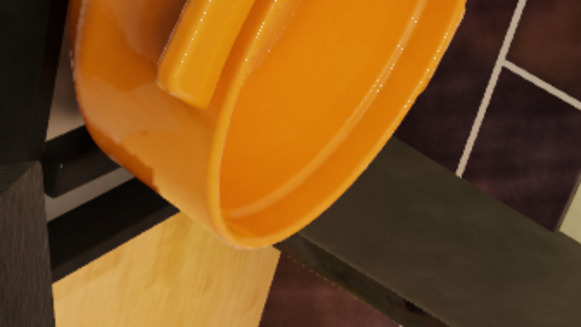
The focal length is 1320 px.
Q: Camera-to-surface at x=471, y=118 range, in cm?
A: 42.4cm
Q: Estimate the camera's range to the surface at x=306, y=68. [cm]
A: 30.2cm
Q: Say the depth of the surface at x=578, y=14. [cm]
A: 38.8cm
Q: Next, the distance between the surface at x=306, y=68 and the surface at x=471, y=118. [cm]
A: 13.4cm
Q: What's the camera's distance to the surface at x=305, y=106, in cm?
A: 29.8cm
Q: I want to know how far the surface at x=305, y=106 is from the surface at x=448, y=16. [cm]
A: 3.8cm
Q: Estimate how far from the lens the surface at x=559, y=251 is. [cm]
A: 41.1cm
